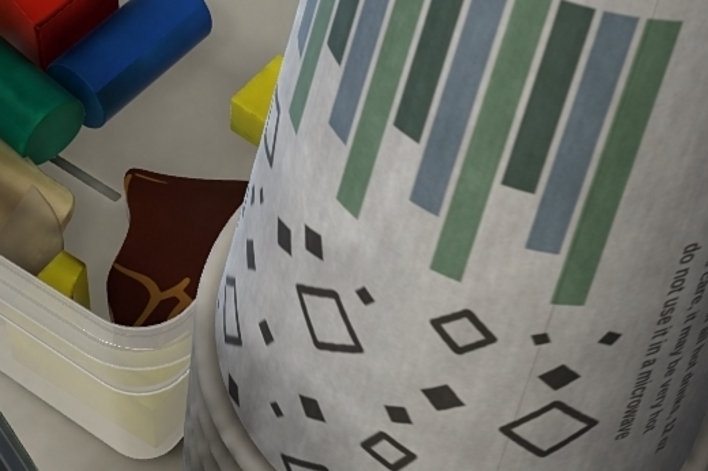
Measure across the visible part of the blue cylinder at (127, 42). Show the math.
Physical span: about 2.8 cm
Endpoints: (107, 17), (157, 78)
Span in the image = sqrt((157 - 107)^2 + (78 - 17)^2) = 79 px
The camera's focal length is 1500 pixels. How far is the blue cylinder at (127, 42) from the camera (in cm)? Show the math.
Distance = focal length * physical span / span in the image = 1500 * 2.8 / 79 = 53.2 cm
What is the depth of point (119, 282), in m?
0.50
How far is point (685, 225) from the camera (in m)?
0.17
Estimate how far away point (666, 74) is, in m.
0.15
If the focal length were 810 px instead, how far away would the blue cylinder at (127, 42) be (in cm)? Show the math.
Distance = focal length * physical span / span in the image = 810 * 2.8 / 79 = 28.7 cm
